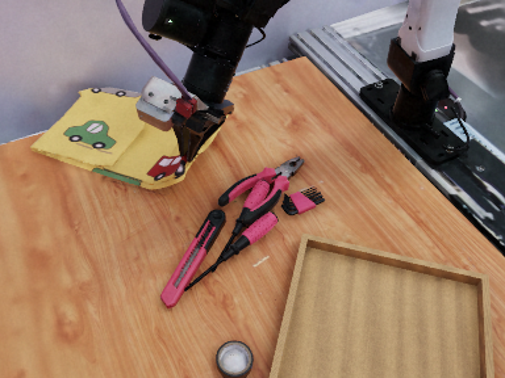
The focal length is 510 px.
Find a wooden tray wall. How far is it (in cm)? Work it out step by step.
Location: (470, 274)
Endpoints: (308, 240), (481, 280)
Size in pixels = √((481 − 308)² + (280 − 240)²) = 178 px
True size ≈ 21.4 cm
Depth = focal length × true size ÷ size in pixels = 510 × 21.4 ÷ 178 = 61.3 cm
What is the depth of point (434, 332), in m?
0.595
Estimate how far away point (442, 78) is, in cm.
71.8
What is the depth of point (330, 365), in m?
0.571
